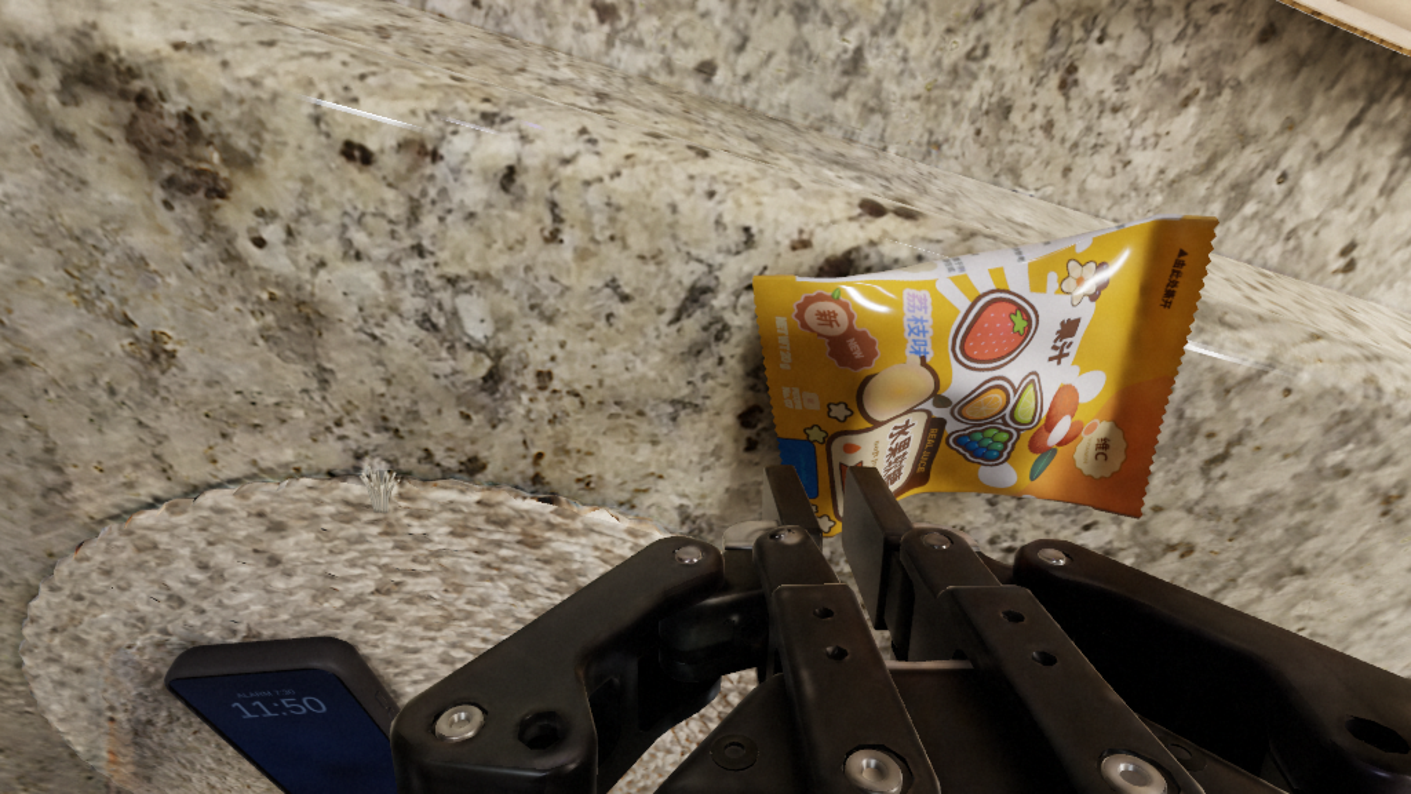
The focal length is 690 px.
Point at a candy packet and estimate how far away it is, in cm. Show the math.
Location: (890, 348)
Endpoints: (774, 424), (1182, 361)
Size in the image = √((1182 - 774)² + (424 - 361)²) = 413 px
Real size ≈ 10.9 cm
Distance from the camera = focal length · real size / size in the image = 690 · 10.9 / 413 = 18.2 cm
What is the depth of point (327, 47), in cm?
16.0
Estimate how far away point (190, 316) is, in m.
0.188
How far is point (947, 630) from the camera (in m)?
0.101
